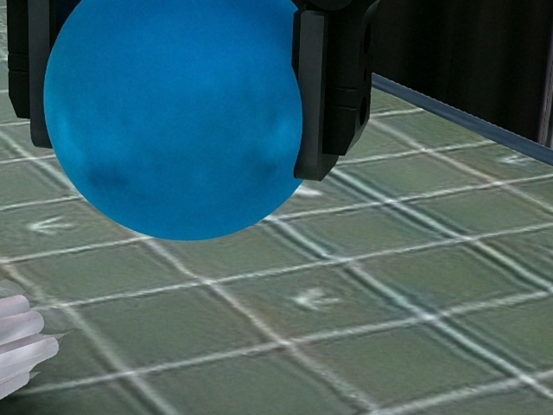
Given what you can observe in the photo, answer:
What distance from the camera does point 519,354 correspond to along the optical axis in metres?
0.485

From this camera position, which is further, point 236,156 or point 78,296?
point 78,296

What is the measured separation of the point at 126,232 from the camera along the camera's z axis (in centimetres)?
56.4

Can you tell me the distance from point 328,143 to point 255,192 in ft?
0.064

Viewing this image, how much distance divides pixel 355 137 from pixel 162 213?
0.148 ft

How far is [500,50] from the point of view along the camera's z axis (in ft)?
3.629

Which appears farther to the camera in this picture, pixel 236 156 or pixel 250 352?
pixel 250 352

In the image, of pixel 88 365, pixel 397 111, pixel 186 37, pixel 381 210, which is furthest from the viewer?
pixel 397 111

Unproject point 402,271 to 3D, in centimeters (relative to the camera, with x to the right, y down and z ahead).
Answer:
(4.1, 2.0, 54.0)

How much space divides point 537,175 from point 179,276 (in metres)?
0.177

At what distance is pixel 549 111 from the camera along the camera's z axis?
3.757ft

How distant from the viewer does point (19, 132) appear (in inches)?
26.25

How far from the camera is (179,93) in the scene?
1.125 ft

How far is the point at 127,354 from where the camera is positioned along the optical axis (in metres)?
0.471

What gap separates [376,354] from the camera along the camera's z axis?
0.480 m

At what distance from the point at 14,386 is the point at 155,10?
126mm

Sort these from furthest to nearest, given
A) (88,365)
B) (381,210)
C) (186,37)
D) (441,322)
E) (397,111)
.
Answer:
1. (397,111)
2. (381,210)
3. (441,322)
4. (88,365)
5. (186,37)

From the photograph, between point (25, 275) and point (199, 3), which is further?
point (25, 275)

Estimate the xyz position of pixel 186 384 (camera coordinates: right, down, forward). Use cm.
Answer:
(-2.5, 4.8, 45.5)

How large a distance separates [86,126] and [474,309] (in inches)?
7.83

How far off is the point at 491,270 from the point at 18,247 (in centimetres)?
15.4

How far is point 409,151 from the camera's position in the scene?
0.669 metres

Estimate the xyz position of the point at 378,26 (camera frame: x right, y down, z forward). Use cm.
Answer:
(6.7, -11.9, 109.8)
